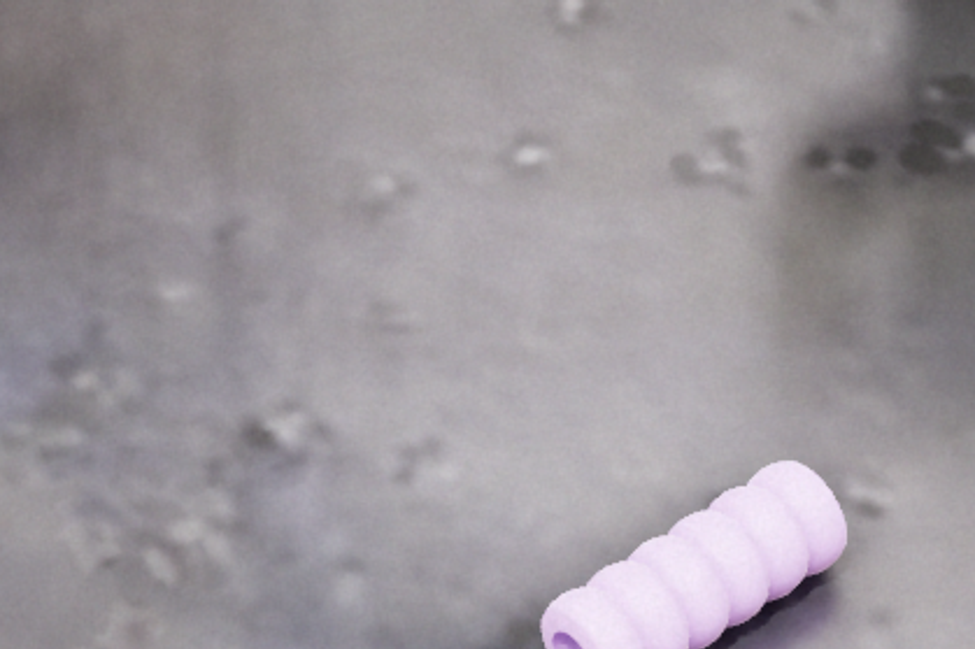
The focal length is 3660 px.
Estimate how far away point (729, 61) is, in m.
0.50
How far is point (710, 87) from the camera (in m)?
0.49
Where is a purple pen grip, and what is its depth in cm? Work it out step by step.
Position in the image: (659, 615)
Edges: (665, 535), (723, 627)
Apparent size = √((723 - 665)² + (627 - 535)²) = 109 px
Physical size ≈ 1.3 cm
Depth = focal length · physical size / apparent size = 3660 · 1.3 / 109 = 43.7 cm
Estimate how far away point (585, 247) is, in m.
0.47
